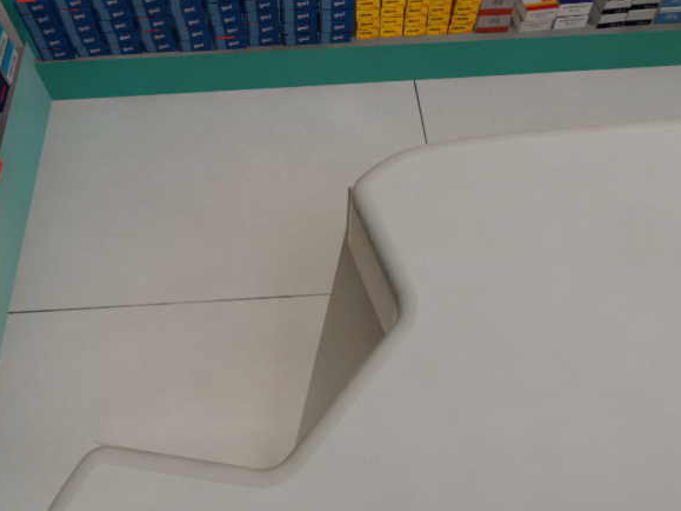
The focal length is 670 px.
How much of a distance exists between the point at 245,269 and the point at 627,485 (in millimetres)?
914

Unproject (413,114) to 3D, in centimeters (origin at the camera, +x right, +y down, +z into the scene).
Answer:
(13.5, -26.2, 125.1)

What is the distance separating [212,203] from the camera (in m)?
1.142

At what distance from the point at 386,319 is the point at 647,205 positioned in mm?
100

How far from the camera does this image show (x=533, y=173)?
0.248 m

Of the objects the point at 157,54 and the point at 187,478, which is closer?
the point at 187,478

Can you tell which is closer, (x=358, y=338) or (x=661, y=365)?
(x=661, y=365)

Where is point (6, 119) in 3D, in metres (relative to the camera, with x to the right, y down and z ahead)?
(-0.544, -0.221, 1.061)

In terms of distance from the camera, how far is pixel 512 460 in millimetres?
197

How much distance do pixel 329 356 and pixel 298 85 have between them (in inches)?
39.27

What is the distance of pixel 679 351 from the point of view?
0.704ft

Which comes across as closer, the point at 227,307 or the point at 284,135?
the point at 227,307

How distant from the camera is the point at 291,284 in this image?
1064 mm

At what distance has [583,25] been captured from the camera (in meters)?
1.239

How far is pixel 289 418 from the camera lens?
37.61 inches

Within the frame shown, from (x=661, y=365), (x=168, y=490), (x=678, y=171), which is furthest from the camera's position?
(x=678, y=171)

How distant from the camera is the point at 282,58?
1.218 metres

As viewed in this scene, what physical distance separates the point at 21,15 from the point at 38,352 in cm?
56.3

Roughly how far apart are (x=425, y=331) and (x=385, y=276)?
2.5 centimetres

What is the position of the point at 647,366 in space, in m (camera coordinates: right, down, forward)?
(0.093, 0.034, 0.212)

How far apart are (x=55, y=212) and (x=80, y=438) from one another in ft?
1.316

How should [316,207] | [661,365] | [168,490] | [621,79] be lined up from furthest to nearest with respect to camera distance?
[621,79] → [316,207] → [661,365] → [168,490]

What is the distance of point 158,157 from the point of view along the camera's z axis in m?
1.192
